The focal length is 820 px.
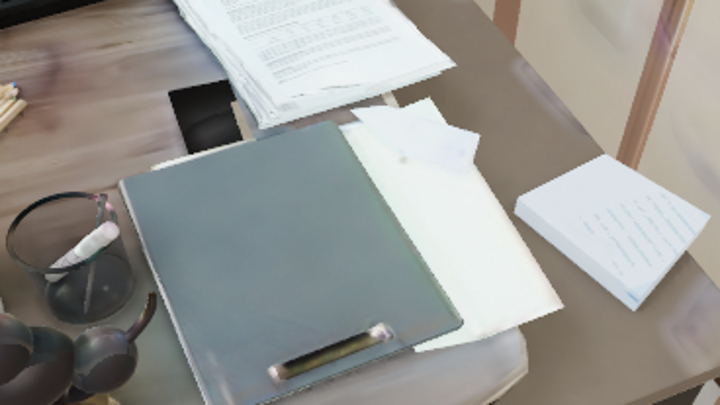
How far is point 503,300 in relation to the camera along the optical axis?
0.770m

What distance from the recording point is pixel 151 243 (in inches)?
32.21

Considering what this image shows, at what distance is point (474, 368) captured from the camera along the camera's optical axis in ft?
2.371

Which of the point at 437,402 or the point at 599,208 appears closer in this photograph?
the point at 437,402

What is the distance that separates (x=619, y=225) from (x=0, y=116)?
0.712 m

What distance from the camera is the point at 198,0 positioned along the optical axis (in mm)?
1071

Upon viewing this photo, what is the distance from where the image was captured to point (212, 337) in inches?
29.24

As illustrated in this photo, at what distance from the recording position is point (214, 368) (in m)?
0.721

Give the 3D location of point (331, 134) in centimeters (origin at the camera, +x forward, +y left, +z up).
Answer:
(91.4, 3.0, 7.5)

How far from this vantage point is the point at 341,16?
1045mm

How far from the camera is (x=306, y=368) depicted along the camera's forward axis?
0.710 m

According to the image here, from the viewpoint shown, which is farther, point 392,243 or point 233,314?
point 392,243

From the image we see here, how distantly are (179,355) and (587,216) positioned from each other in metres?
0.497

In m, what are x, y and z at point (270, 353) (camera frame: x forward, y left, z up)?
(0.730, 0.078, -0.134)

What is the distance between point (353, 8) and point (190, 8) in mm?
205

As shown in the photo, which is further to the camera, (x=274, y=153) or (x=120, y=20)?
(x=120, y=20)

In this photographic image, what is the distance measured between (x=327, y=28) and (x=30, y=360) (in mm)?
581

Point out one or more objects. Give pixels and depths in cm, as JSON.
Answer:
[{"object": "dark grey stationery", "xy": [310, 241], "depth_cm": 81.4}, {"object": "dark brown ornament", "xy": [53, 398], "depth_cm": 61.4}, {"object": "white sheets", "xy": [486, 292], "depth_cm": 77.7}]
